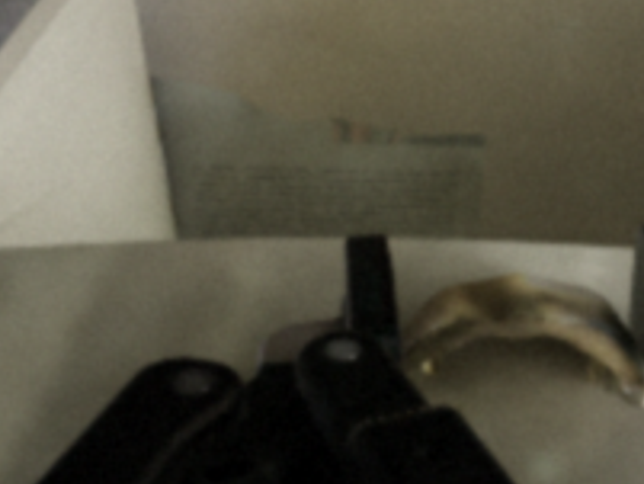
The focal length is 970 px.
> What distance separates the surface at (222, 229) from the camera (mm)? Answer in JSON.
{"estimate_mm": 695}
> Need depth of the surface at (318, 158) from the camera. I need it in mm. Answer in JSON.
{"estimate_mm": 645}
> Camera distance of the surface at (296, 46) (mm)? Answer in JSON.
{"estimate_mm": 591}
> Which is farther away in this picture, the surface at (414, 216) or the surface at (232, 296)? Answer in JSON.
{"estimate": "surface at (414, 216)"}
